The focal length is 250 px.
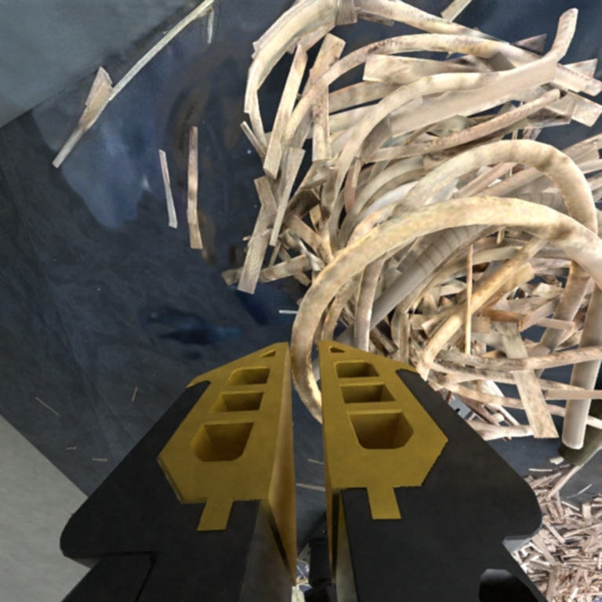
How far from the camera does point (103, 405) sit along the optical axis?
45.1 centimetres

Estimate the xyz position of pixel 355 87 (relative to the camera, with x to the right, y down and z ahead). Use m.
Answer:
(0.042, -0.163, 0.190)

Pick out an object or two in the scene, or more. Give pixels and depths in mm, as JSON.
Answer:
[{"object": "long curved strand", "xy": [378, 309], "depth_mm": 140}, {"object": "curved rattan strip", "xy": [307, 314], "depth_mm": 84}]

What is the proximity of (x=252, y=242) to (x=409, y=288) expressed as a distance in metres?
0.125

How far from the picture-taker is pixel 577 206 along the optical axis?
10.8 centimetres

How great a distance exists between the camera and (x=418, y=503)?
3.2 cm

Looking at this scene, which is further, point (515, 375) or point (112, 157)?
point (112, 157)

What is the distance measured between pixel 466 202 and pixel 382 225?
0.082ft

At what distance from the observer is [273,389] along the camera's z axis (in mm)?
61

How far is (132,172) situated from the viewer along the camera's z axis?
0.886 feet

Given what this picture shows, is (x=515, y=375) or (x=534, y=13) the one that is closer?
(x=515, y=375)

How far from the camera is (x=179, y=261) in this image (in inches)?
12.17

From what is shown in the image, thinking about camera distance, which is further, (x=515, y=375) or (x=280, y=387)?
(x=515, y=375)

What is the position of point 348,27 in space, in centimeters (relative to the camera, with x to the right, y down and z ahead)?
(3.8, -22.2, 20.1)

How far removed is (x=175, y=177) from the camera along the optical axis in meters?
0.267

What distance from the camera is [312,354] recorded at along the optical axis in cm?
34.7

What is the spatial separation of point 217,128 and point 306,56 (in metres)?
0.100

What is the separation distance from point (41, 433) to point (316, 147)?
0.751m
